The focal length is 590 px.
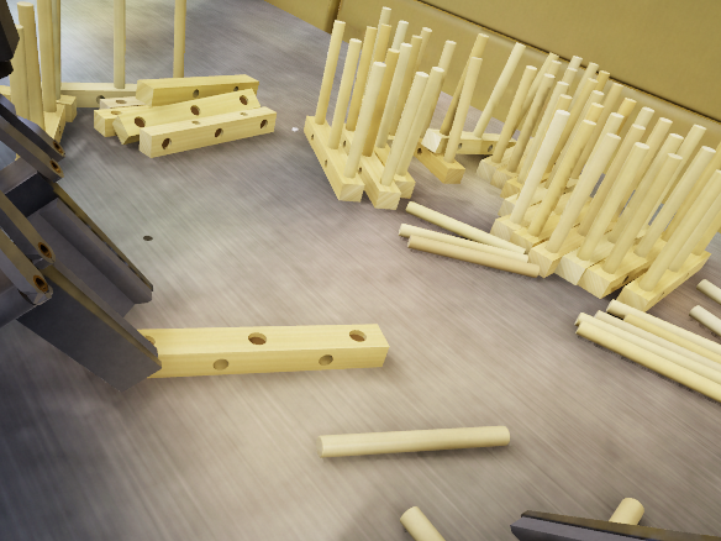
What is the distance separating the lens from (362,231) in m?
0.430

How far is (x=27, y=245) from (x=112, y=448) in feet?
0.306

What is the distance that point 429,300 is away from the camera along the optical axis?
37.6 cm

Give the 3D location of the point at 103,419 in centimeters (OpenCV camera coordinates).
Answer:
(-10.9, 6.3, 23.8)

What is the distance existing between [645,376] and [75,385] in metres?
0.316

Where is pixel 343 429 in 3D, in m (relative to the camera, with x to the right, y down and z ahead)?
(-0.008, 0.073, 0.269)

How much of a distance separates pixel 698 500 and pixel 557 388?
0.081m

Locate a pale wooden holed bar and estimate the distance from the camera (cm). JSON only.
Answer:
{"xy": [241, 350], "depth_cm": 27.3}

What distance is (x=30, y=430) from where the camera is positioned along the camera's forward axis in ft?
0.734

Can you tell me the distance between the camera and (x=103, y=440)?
0.229 meters

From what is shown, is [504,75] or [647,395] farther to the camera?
[504,75]

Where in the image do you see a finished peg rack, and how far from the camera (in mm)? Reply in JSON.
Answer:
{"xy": [332, 158], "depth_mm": 489}

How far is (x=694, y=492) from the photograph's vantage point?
29.4 cm

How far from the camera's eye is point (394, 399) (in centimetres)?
29.4

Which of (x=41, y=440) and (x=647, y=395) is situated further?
(x=647, y=395)

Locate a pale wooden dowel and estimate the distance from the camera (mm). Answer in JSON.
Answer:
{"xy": [356, 444], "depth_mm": 252}

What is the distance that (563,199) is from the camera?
20.96 inches

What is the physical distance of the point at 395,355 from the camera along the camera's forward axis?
0.323 metres

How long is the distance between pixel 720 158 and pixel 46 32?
0.493 metres

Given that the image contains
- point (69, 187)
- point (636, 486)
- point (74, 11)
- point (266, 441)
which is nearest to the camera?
point (266, 441)
